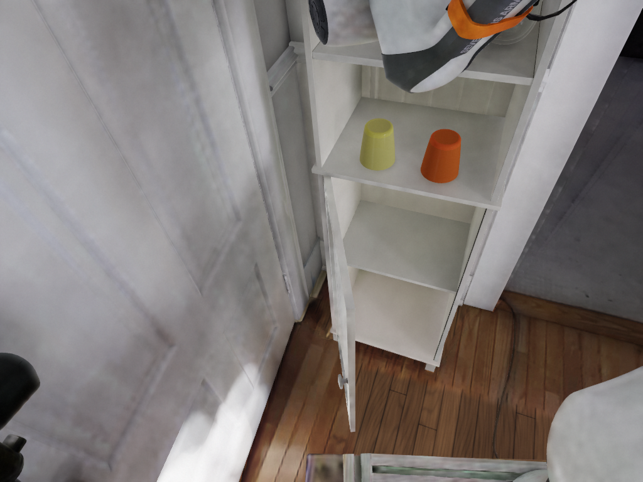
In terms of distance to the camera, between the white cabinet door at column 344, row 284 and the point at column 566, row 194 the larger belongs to the point at column 566, row 194.
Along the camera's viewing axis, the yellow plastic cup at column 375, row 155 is 33.1 in out.
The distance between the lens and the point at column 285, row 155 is 44.9 in.
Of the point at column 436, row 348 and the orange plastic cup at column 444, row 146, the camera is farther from the point at column 436, row 348.
